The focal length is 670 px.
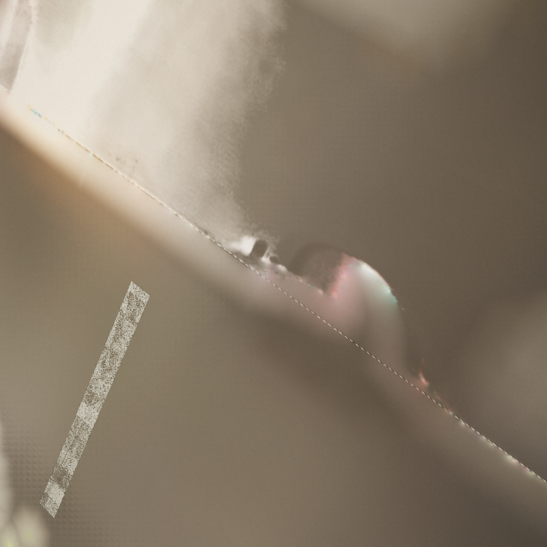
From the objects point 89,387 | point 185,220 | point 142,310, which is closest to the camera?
point 185,220

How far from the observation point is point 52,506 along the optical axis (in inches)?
29.22

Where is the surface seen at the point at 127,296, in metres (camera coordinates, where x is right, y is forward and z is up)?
(-0.140, 0.644, -0.022)

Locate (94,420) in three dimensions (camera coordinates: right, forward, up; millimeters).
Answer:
(-184, 690, -150)

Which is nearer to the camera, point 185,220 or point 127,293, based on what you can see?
point 185,220

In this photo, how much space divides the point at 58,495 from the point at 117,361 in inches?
7.45

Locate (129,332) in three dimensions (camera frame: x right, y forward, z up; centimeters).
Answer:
(-13.9, 65.0, -5.7)

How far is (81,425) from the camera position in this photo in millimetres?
701

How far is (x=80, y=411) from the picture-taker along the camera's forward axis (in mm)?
699

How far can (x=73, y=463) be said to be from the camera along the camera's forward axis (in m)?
0.716

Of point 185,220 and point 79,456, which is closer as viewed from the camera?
point 185,220

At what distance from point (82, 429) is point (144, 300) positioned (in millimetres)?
172

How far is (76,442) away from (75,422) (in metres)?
0.023

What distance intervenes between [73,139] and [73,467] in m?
0.344

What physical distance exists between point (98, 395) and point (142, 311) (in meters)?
0.111

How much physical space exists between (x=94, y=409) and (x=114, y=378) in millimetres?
47

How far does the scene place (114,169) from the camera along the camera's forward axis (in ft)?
2.062

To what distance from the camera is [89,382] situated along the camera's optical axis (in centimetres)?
68.6

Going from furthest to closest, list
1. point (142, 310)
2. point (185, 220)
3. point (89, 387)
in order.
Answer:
point (89, 387), point (142, 310), point (185, 220)

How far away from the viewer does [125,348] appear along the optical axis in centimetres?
65.5

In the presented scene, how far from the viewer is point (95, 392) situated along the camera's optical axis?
0.684m

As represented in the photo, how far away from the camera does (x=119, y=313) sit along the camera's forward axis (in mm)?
652

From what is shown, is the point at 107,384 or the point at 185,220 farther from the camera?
the point at 107,384
